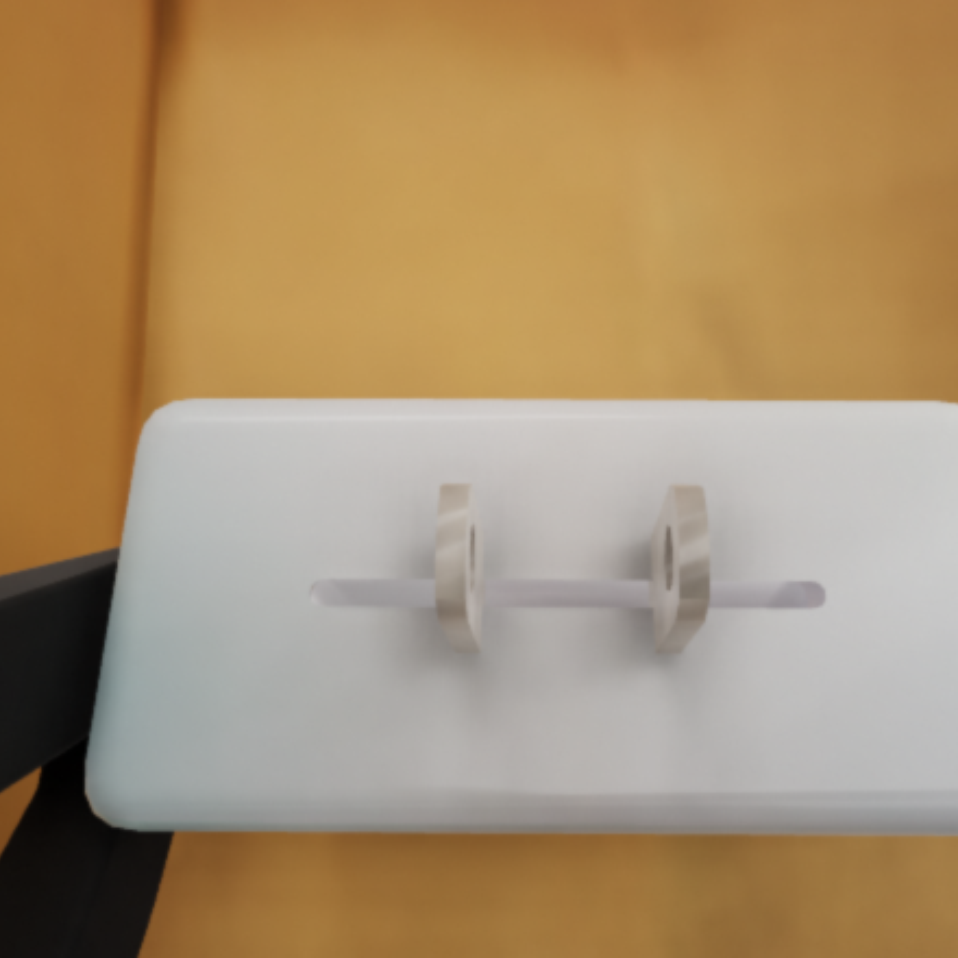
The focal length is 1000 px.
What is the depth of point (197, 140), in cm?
12.9
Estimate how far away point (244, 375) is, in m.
0.123
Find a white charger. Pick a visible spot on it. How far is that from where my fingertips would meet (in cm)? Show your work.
Where the fingertips would meet: at (597, 616), depth ≈ 7.8 cm
White charger: at (756, 586), depth ≈ 10.3 cm
Forward = object depth − fingertip depth = 10.3 − 7.8 = 2.5 cm
Right of the fingertips ≈ 1.8 cm
Down from the fingertips ≈ 0.1 cm
Straight-line distance = √(forward² + right² + down²) = √(2.5² + 1.8² + 0.1²) = 3.1 cm
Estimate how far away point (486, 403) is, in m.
0.062
